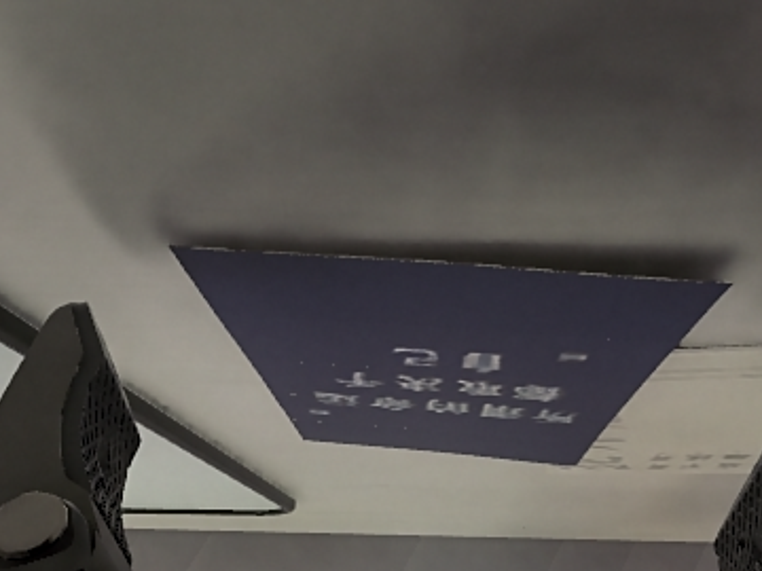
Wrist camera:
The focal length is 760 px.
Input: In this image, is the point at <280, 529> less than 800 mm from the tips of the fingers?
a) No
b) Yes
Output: b)
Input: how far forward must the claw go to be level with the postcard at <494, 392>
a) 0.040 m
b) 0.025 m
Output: b)
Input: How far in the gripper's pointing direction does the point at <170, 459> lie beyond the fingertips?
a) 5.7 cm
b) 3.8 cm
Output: a)
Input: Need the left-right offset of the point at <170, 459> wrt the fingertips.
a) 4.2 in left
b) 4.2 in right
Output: a)
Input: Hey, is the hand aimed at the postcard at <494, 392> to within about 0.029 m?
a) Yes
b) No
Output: b)
